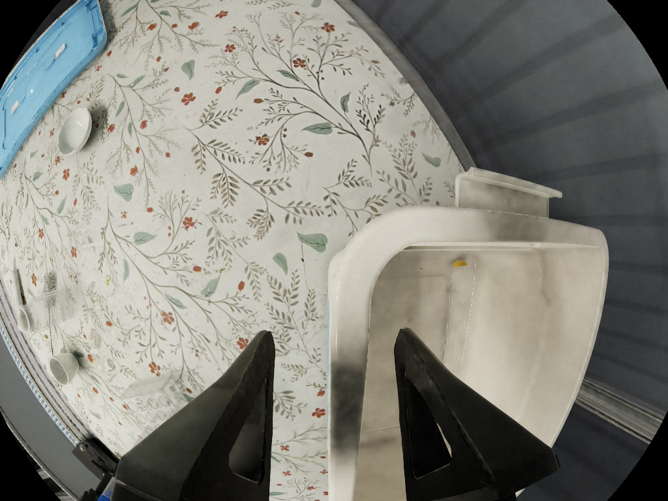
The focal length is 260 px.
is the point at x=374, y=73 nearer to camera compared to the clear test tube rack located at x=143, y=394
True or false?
false
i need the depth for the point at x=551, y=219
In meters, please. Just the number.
0.104
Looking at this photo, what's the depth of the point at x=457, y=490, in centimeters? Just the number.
3.8
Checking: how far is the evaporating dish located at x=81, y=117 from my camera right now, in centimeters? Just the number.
17.9
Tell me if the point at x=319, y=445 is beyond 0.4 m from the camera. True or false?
false
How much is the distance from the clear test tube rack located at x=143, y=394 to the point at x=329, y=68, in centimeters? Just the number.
42.6
